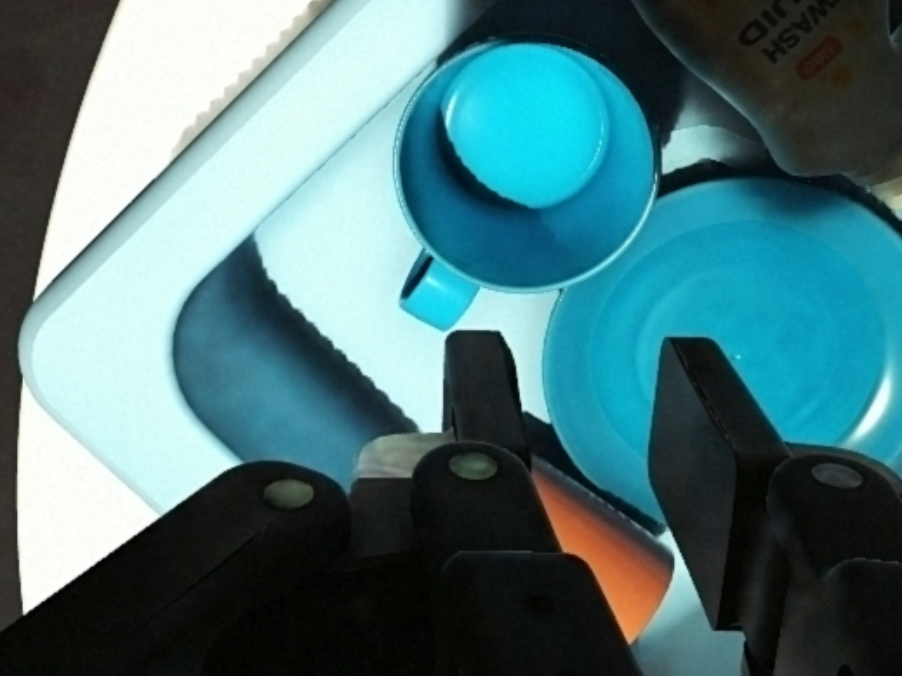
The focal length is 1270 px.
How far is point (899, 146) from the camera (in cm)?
28.6
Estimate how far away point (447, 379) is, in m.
0.164
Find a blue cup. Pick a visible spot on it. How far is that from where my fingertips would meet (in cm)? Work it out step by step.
Where the fingertips would meet: at (570, 399), depth: about 17.2 cm
Blue cup: at (525, 119), depth: about 31.1 cm
Ahead = object depth - fingertip depth = 31.1 - 17.2 = 13.9 cm
Right of the fingertips: about 1.4 cm
Down from the fingertips: about -5.3 cm
Distance = sqrt(ahead^2 + right^2 + down^2) = sqrt(13.9^2 + 1.4^2 + (-5.3)^2) = 14.9 cm
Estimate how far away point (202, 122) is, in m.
0.366
